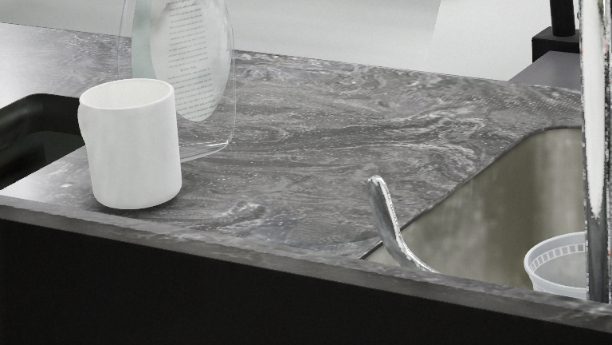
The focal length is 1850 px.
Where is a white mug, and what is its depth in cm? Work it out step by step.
Location: (147, 156)
Endpoints: (87, 148), (178, 140)
Span in pixels = √((178 - 87)² + (148 - 140)²) = 91 px
Actual span ≈ 7.5 cm
Distance from the camera = focal length × actual span / span in pixels = 1850 × 7.5 / 91 = 152.5 cm
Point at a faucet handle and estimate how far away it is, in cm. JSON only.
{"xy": [378, 198], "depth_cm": 123.6}
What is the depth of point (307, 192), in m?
1.521
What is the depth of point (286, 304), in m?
1.132
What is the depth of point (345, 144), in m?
1.619
